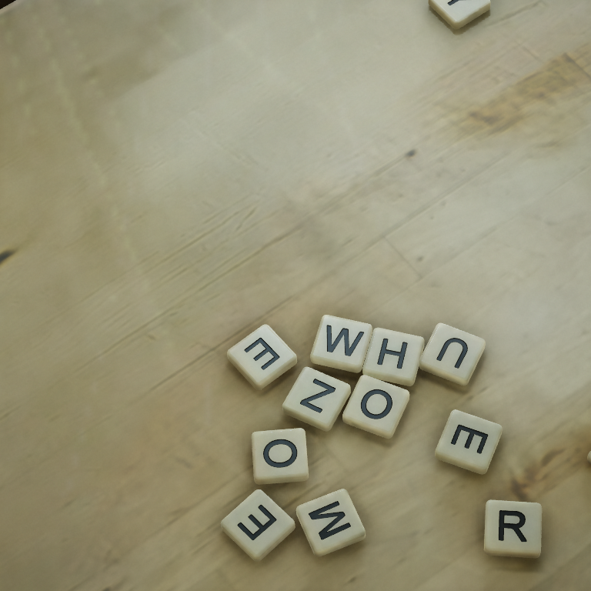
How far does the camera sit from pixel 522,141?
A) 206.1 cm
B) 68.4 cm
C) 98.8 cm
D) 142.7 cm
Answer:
B) 68.4 cm
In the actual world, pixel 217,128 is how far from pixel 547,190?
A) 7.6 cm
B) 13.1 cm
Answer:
B) 13.1 cm
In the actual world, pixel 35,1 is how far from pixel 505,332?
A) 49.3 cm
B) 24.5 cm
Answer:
B) 24.5 cm
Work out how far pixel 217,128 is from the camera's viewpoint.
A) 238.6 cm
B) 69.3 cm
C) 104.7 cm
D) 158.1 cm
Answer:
B) 69.3 cm
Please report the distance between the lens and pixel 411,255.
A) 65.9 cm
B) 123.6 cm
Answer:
A) 65.9 cm
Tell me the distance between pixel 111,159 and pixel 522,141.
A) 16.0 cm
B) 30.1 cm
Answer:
A) 16.0 cm
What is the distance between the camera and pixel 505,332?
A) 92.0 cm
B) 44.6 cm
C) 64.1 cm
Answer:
C) 64.1 cm
